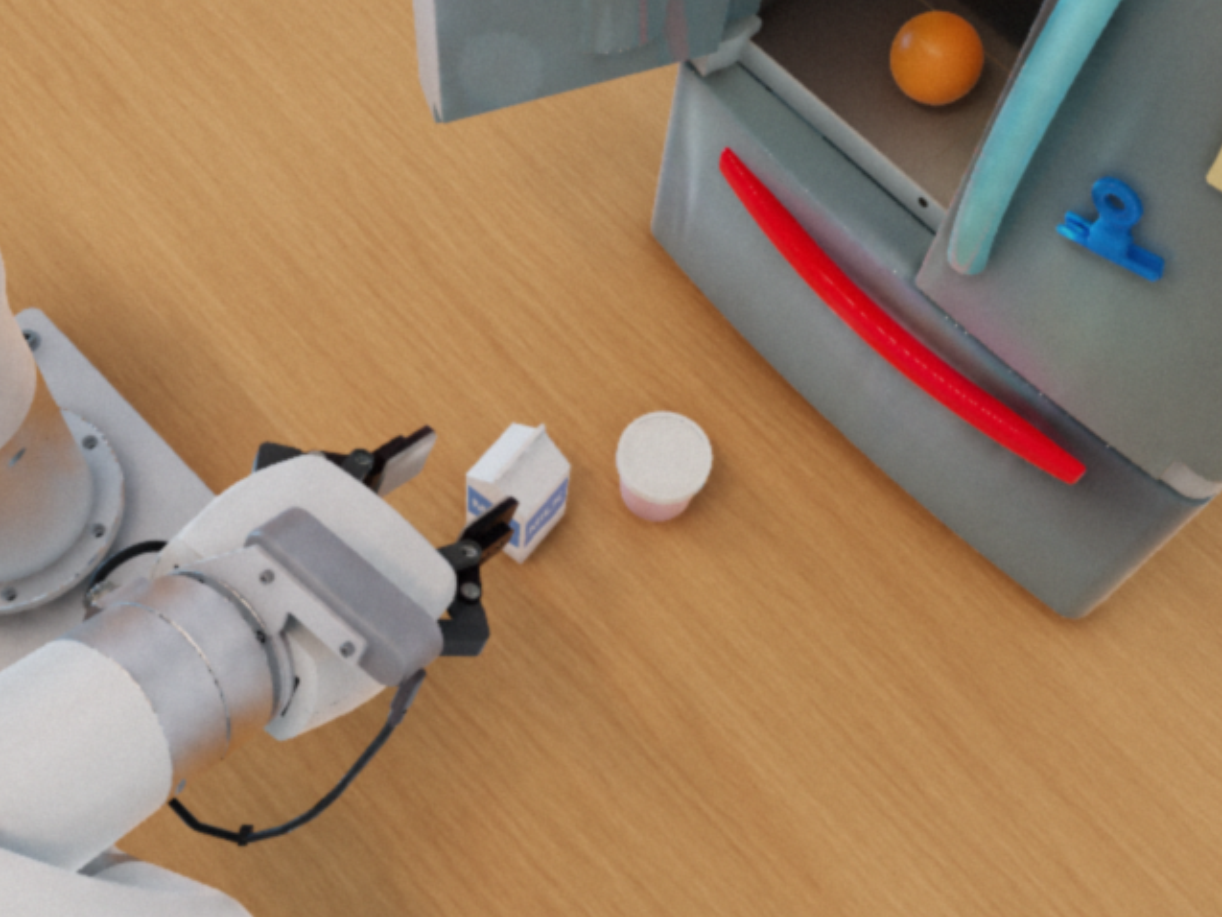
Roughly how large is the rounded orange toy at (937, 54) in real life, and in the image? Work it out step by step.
Physical size: about 4.9 cm
Edges: (937, 11), (937, 105)
Apparent size = 105 - 11 = 94 px
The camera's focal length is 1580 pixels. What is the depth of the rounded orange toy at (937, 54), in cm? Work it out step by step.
Distance from the camera = focal length * physical size / apparent size = 1580 * 4.9 / 94 = 82.4 cm
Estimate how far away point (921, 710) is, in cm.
92.3
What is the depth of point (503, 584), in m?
0.93
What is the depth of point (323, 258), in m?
1.02
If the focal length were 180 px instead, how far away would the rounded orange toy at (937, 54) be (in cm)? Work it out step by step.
Distance from the camera = focal length * physical size / apparent size = 180 * 4.9 / 94 = 9.4 cm
